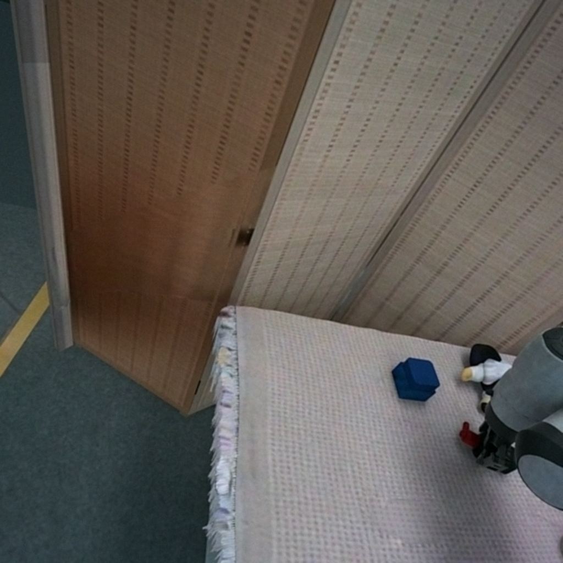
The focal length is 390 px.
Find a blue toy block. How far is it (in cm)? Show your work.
Location: (414, 383)
Edges: (409, 357), (422, 401)
Span in the image = sqrt((422 - 409)^2 + (401 - 357)^2) = 46 px
Real span: about 9.3 cm
Depth = focal length * real span / span in the image = 390 * 9.3 / 46 = 78.8 cm
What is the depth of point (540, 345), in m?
0.498
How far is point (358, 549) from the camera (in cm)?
55.7
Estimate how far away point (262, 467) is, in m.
0.593
